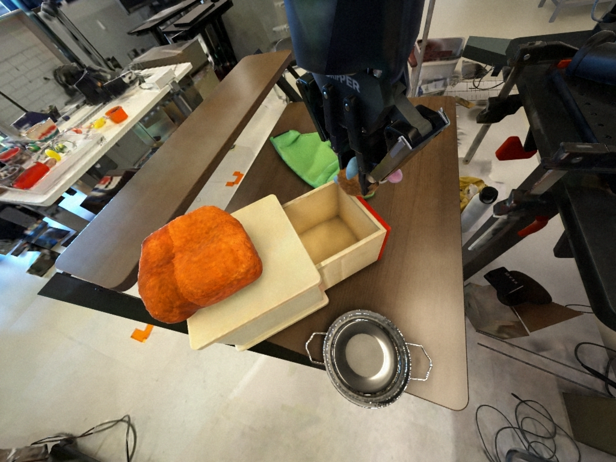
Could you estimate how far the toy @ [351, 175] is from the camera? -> 0.207 metres
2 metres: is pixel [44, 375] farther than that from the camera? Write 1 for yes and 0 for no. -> 0
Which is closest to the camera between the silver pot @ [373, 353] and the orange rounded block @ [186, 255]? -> The orange rounded block
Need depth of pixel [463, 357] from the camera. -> 0.250 metres
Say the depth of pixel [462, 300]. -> 0.281 metres
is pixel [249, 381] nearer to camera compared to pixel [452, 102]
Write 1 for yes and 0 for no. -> 0
